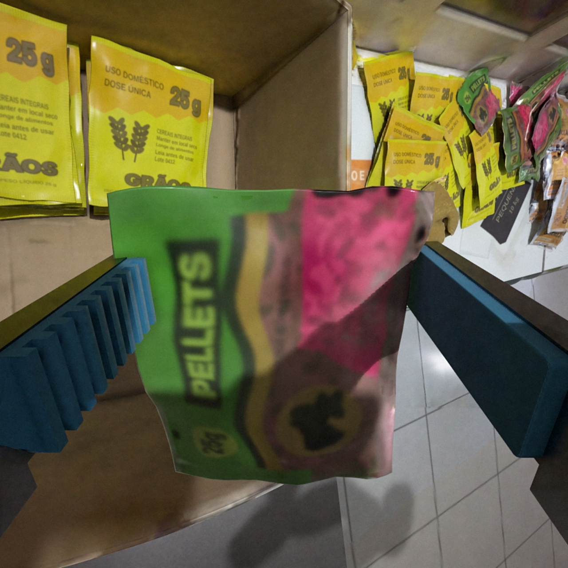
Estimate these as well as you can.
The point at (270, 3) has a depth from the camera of 7.6 inches.
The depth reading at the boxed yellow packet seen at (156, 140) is 9.6 inches.
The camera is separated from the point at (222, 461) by 4.2 inches.
